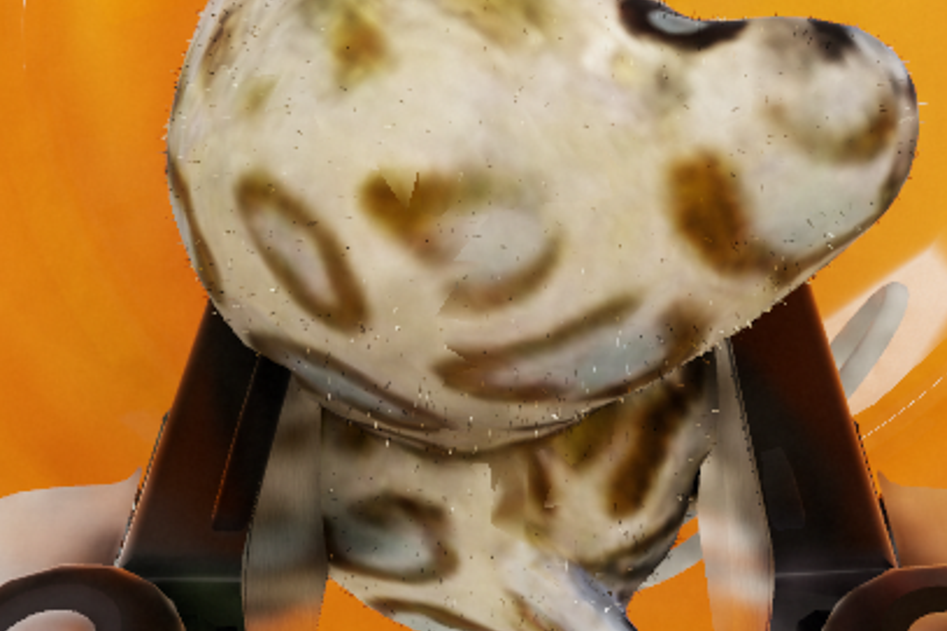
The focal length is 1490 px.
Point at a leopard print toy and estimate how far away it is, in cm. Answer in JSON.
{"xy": [478, 285], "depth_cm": 7.8}
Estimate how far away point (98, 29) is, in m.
0.153
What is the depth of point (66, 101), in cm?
15.6
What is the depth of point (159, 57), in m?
0.155
